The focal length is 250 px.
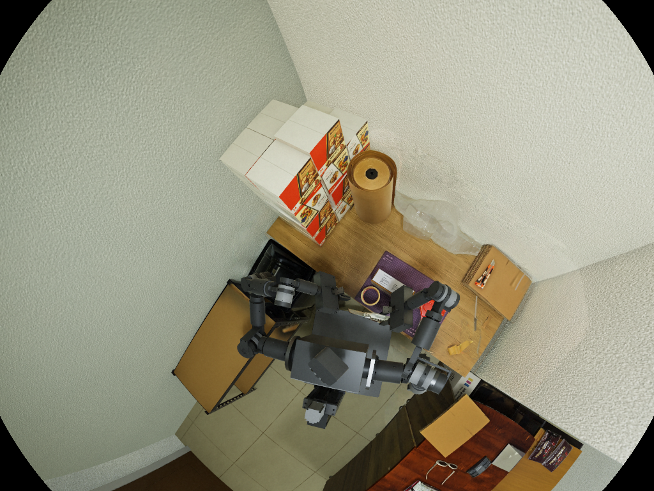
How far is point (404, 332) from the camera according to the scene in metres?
1.180

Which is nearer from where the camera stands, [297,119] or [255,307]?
[297,119]

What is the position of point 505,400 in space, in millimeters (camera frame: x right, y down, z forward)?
(1209, 1049, 1195)

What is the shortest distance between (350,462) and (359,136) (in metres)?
2.355

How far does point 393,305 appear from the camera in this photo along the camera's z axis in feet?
3.011

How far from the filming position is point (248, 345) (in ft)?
3.360

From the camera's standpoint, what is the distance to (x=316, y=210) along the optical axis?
3.444ft

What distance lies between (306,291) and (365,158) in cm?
58.2

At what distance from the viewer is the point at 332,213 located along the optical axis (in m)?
1.222

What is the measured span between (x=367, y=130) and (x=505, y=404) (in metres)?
1.891

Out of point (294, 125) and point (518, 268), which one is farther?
point (518, 268)

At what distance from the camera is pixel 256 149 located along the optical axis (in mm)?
837

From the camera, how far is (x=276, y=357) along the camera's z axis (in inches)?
40.84

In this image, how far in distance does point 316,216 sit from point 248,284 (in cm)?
41.2

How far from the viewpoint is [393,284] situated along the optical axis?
3.678ft

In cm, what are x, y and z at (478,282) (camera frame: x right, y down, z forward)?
(72.9, 18.0, 106.4)

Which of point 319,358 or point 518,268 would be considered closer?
point 319,358
